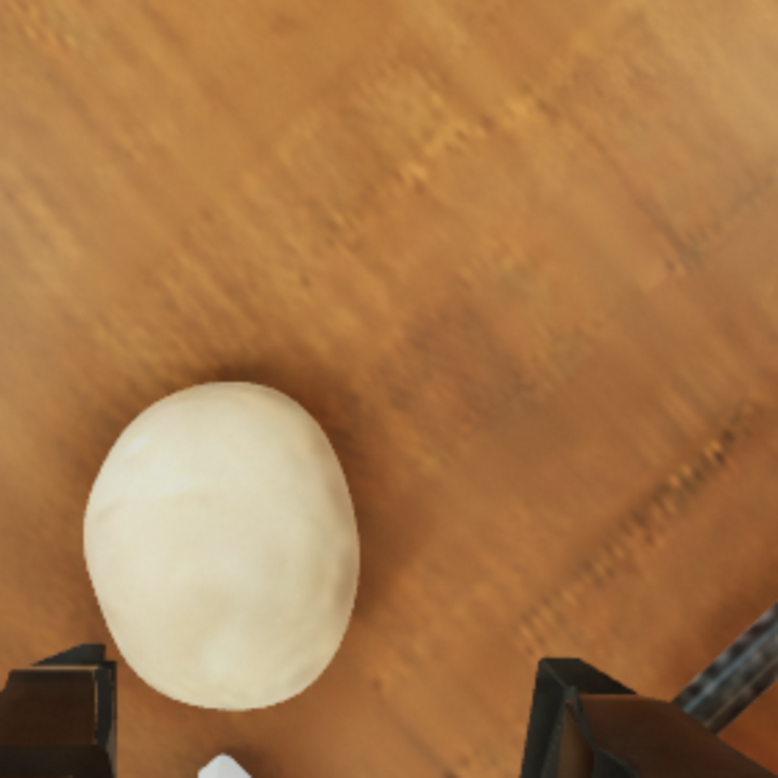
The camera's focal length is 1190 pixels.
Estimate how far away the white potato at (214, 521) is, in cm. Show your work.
Actual size ≈ 5.3 cm
Opposite edges: (172, 393), (275, 702)
Size in pixels = √((275 - 172)² + (702 - 393)²) = 326 px
Depth = focal length × actual size / size in pixels = 1190 × 5.3 / 326 = 19.3 cm
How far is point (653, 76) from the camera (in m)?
0.200
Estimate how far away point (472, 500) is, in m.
0.217
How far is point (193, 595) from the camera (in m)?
0.185
